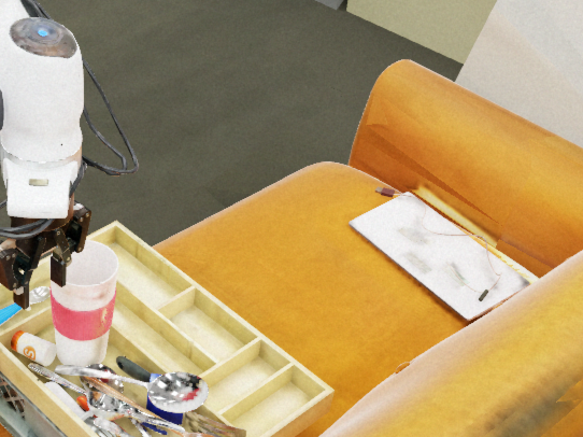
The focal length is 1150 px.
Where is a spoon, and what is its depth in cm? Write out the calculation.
Pixel: (103, 406)
Edge pixels: (87, 401), (182, 427)
Size in pixels = √((182 − 87)² + (427 − 401)²) = 98 px
Real size ≈ 13.0 cm
Depth = focal length × real size / size in pixels = 1150 × 13.0 / 98 = 152.6 cm
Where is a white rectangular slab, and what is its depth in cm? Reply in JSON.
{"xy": [430, 241], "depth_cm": 198.8}
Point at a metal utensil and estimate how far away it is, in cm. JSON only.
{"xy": [167, 392], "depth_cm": 148.5}
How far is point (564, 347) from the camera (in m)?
1.22
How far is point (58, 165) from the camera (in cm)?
123.0
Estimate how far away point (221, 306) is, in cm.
163.8
